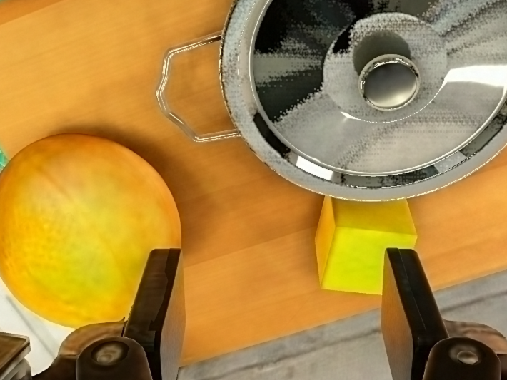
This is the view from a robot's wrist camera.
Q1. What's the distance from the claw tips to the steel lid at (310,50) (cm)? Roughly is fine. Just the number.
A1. 7

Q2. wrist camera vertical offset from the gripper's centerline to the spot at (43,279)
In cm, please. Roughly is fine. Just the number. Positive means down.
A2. 3

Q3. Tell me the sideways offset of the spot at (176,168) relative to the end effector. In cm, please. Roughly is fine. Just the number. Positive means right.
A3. -4

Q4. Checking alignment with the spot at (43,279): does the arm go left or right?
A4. left

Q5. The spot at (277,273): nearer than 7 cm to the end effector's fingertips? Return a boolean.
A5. false

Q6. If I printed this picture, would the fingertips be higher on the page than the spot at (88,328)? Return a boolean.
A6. true

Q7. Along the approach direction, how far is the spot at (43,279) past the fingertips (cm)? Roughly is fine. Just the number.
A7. 5

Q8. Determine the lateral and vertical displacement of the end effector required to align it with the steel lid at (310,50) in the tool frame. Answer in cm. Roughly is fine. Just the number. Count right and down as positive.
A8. (1, -4)

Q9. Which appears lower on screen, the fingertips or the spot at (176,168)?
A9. the fingertips

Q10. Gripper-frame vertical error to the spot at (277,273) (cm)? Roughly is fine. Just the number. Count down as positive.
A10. 7

